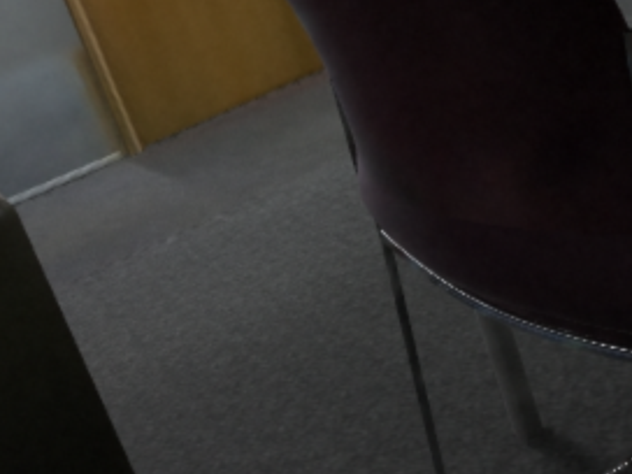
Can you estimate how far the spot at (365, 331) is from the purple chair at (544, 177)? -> 123.5 centimeters
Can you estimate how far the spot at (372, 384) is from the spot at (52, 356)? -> 103.2 centimeters
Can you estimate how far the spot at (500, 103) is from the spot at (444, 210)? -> 13.4 centimeters
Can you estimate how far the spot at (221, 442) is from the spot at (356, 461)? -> 28.1 centimeters
